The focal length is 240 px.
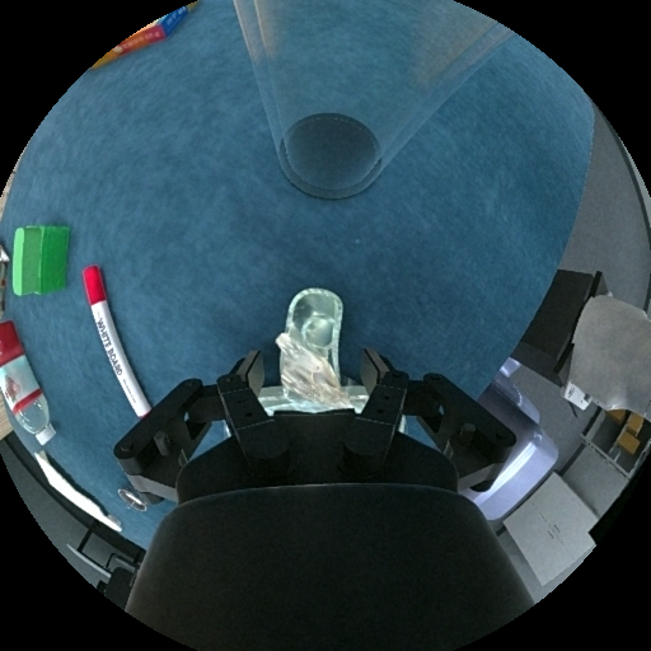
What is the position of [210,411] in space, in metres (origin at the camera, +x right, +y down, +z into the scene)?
(-0.054, 0.040, 0.100)

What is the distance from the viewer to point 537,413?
36.8 centimetres

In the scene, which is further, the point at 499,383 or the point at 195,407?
the point at 499,383

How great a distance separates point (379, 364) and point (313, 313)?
0.048 metres

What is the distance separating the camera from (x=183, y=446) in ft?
0.255

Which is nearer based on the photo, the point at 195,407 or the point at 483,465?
the point at 483,465

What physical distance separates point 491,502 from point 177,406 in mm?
455

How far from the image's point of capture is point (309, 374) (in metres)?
0.135

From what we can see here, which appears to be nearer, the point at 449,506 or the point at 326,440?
the point at 449,506

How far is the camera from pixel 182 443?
0.077 meters

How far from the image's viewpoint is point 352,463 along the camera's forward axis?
55mm

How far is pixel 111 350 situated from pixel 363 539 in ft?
0.748

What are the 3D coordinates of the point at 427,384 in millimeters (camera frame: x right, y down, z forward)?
(47, 27, 102)

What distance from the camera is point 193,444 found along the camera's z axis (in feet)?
0.281

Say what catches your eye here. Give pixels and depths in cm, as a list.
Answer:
- green block (60, 270): 12.9 cm

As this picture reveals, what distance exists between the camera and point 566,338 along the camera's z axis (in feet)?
0.652

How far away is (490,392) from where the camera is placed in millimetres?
355
